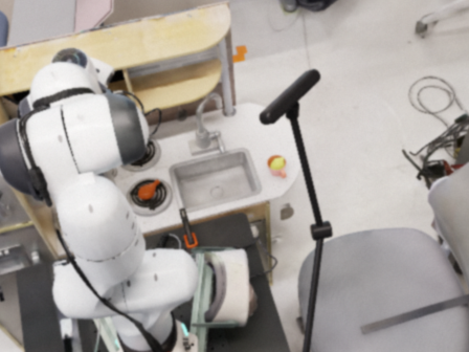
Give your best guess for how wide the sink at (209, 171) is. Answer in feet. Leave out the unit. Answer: 0.8
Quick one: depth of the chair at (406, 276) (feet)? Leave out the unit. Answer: 6.4
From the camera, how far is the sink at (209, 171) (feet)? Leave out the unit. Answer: 6.8
